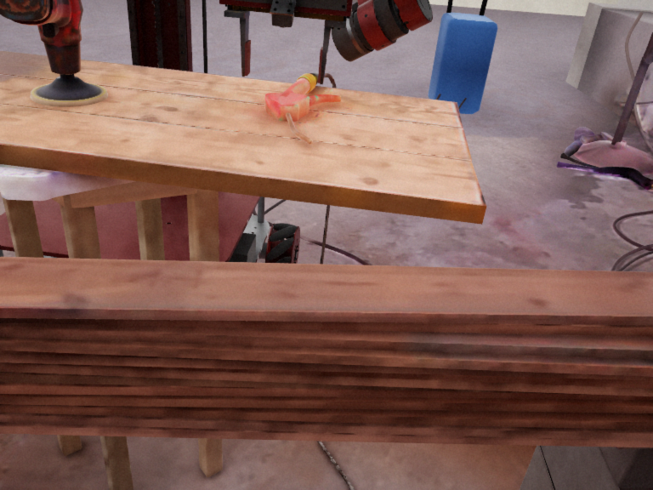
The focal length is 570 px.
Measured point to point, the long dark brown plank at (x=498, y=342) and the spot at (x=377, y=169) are 24.5 cm apart.
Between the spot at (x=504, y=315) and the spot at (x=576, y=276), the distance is 11.9 cm.
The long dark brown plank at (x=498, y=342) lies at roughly 51.6 cm from the camera.
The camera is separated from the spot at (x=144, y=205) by 101.3 cm.
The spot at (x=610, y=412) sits 59.4 cm from the camera.
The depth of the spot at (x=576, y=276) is 58.2 cm.
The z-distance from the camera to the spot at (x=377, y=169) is 65.7 cm.
